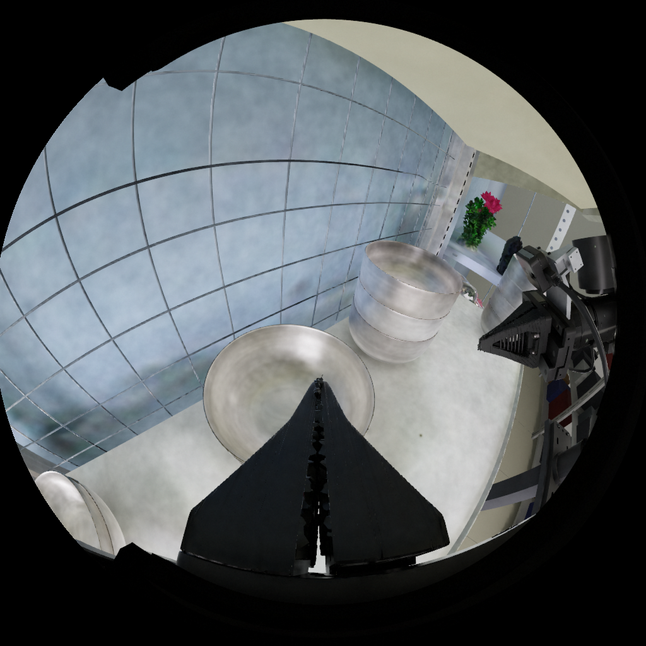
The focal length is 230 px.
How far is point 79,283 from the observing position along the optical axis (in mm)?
88

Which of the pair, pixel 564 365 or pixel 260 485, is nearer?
pixel 260 485

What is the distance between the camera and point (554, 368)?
14.2 centimetres

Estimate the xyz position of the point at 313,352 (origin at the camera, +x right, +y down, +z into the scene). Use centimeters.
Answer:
(-0.8, 2.7, 20.7)

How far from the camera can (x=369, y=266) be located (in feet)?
0.806

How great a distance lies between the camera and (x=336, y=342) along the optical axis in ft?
0.637

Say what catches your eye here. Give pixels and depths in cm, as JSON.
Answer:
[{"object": "straight-sided steel bowl", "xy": [416, 274], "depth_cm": 31.9}, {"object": "green plastic plant", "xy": [481, 214], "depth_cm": 48.1}]

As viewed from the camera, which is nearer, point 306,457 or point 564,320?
point 306,457

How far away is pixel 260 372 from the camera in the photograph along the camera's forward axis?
0.653 ft

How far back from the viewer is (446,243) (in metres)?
0.499

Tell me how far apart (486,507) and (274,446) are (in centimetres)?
56.9

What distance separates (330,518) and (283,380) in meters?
0.182

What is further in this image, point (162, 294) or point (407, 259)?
point (407, 259)

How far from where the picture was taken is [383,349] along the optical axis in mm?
279

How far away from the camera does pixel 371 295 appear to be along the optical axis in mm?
255

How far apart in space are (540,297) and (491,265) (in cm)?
39.5

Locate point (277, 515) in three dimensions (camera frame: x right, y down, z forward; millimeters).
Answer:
(-8, 32, 28)

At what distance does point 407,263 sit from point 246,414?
0.296 metres
